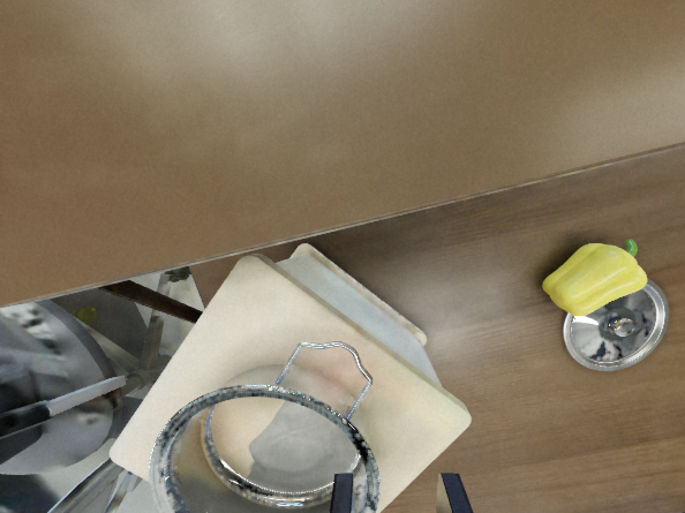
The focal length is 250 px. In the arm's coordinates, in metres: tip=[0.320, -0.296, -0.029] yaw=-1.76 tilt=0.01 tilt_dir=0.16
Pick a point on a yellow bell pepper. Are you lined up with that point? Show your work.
Yellow bell pepper: pixel (591, 281)
Where the gripper would land: (389, 422)
Gap right in the image ~ 0.164 m
Gap up in the image ~ 0.065 m
Image right, in the arm's axes = (cos(yaw), sin(yaw)) = (cos(-1.76), sin(-1.76)) = (-0.188, -0.982)
Image up, in the arm's axes = (-sin(yaw), cos(yaw)) = (0.982, -0.188)
Move = gap right * image right + gap up * image up = 0.164 * (-0.188, -0.982) + 0.065 * (0.982, -0.188) = (0.033, -0.173) m
New position = tip + move = (0.320, -0.296) + (0.033, -0.173) = (0.353, -0.469) m
Distance to move = sqrt(0.033**2 + (-0.173)**2) = 0.176 m
Lined up (within 0.02 m)? 0.176 >= 0.02, so no
